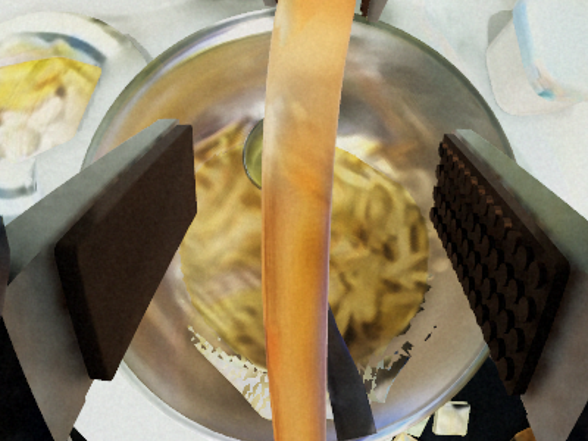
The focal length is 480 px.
1. What distance separates the round plate near (44,121) from the camera?
Approximately 0.28 m.
2. How far from the camera would you say the small white tub near (572,43) is?
Looks like 0.26 m.
3. What's the distance to the metal spoon near (347,400) from the camera position?
That's 0.20 m.
4. How far away does pixel (350,343) sit from the point where this was shot?
Looks like 0.27 m.
